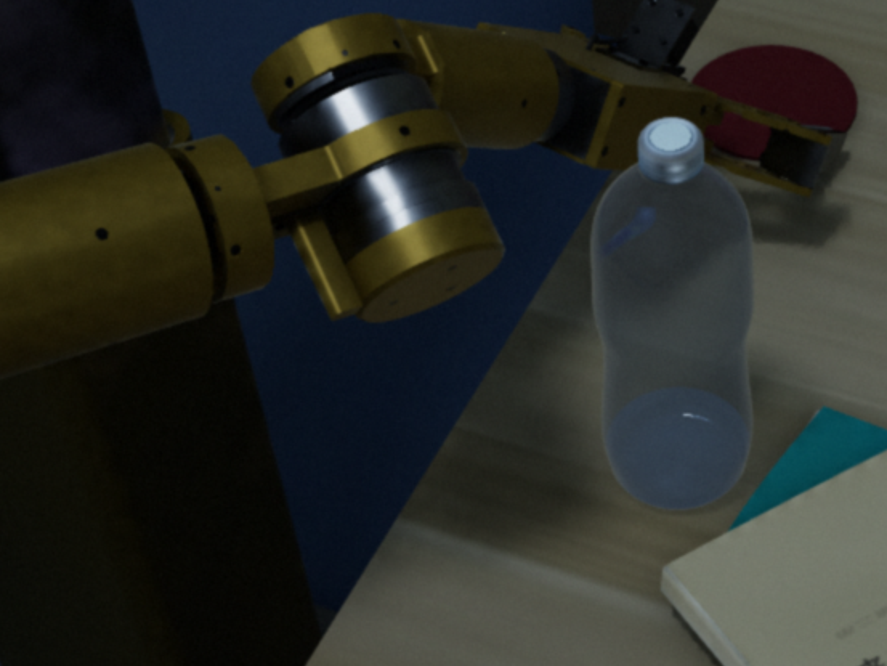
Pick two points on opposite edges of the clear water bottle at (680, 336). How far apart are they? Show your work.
Actual span ~ 6.3 cm
Endpoints: (600, 336), (747, 336)
Span in pixels = 747 - 600 = 147 px
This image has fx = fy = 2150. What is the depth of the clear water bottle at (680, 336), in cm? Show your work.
Distance from the camera = focal length * actual span / span in pixels = 2150 * 6.3 / 147 = 92.1 cm
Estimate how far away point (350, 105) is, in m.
0.801
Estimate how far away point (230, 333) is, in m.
1.267
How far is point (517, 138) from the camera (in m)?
0.928
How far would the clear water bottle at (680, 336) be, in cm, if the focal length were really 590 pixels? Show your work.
Distance from the camera = focal length * actual span / span in pixels = 590 * 6.3 / 147 = 25.3 cm
